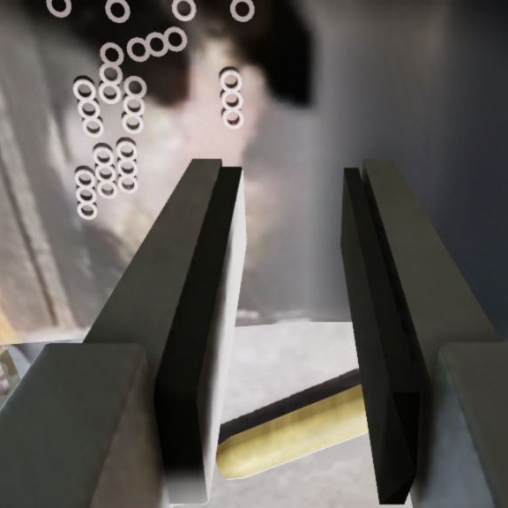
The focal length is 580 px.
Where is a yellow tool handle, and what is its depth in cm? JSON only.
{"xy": [283, 444], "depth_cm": 16.1}
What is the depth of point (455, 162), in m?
0.106
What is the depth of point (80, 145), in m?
0.112
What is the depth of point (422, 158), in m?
0.110
